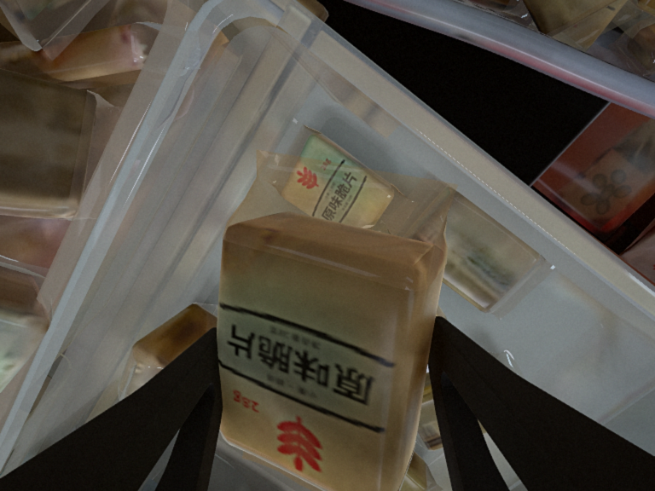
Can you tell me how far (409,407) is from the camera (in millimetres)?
97

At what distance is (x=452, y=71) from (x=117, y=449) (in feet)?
1.231

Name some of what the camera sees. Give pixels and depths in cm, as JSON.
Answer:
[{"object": "wrapped snack", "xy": [307, 261], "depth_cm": 8.7}]

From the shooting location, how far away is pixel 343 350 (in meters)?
0.089

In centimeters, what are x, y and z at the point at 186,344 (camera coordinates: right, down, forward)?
(-9.8, 6.9, 28.1)

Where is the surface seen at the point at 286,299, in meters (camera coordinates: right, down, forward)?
(-0.009, 0.012, 0.092)

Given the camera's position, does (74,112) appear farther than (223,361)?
Yes

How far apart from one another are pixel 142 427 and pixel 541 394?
0.222 ft

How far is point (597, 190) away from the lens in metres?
0.446

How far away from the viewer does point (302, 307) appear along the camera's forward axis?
0.091m

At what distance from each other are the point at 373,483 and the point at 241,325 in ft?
0.160

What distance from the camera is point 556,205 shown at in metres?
0.478

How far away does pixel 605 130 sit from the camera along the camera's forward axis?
0.423 metres

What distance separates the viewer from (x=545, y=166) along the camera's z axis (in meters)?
0.372

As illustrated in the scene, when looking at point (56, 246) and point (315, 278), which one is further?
point (56, 246)

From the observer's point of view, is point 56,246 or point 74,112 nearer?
point 74,112

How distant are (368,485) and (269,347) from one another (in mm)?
40

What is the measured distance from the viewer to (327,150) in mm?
243
